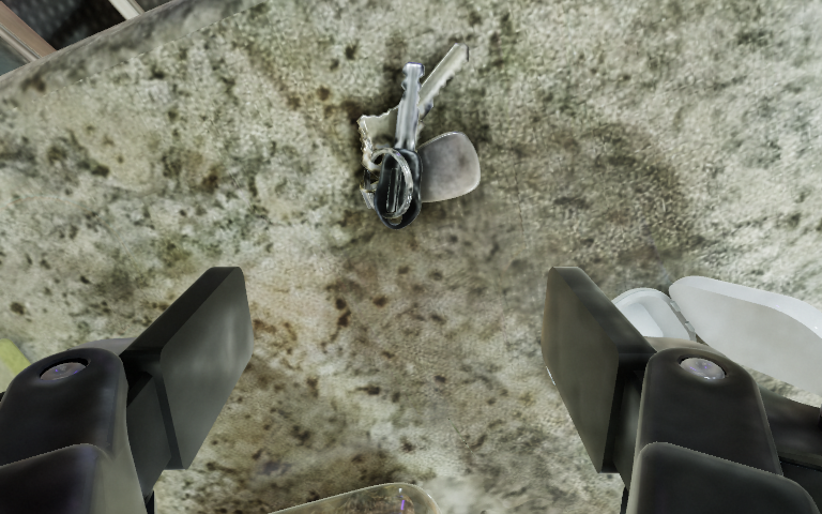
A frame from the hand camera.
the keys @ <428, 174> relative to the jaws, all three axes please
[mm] 11 mm right, then 13 mm up, then 85 mm forward
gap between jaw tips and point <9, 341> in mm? 211 mm
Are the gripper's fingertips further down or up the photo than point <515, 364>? Up
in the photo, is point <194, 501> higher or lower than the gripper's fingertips Lower
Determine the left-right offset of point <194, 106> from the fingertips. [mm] 79 mm left
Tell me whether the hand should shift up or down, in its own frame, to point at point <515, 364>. Down
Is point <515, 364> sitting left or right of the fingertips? Right
